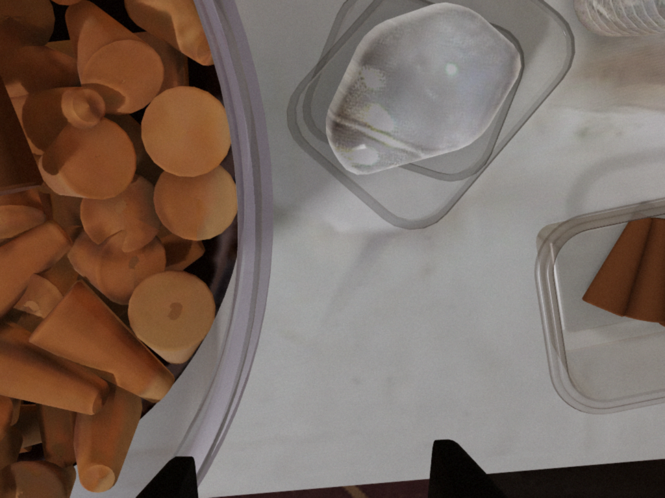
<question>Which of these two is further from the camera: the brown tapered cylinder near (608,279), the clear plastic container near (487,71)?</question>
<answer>The brown tapered cylinder.</answer>
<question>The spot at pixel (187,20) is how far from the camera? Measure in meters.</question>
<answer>Around 0.162 meters.</answer>
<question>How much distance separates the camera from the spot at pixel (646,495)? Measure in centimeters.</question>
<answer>Around 95.3 centimeters.</answer>
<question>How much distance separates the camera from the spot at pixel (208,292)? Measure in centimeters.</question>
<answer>Around 15.8 centimeters.</answer>
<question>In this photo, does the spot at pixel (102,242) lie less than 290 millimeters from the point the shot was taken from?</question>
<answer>Yep.</answer>
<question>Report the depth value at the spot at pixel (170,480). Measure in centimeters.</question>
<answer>Around 9.9 centimeters.</answer>
